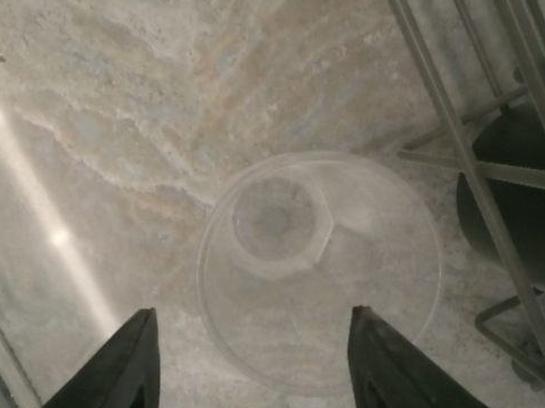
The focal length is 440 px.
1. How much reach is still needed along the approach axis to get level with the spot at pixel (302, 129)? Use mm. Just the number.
147
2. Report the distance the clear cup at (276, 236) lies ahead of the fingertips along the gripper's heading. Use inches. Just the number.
4.7
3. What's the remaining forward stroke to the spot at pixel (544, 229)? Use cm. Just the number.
5.8
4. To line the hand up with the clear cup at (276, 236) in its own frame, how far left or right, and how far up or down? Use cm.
right 2.0 and down 5.5
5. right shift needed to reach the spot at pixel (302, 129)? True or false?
true
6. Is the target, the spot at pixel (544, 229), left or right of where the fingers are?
right
